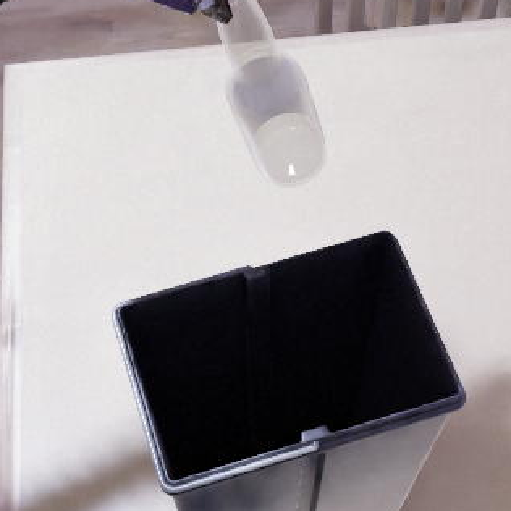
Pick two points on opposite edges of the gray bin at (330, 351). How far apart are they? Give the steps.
Real span ~ 22.1 cm
Edge pixels: (148, 448), (450, 360)
Span in pixels = sqrt((450 - 148)**2 + (448 - 360)**2) = 315 px
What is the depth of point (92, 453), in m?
1.179
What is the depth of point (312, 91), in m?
1.388
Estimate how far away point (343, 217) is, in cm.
129.8
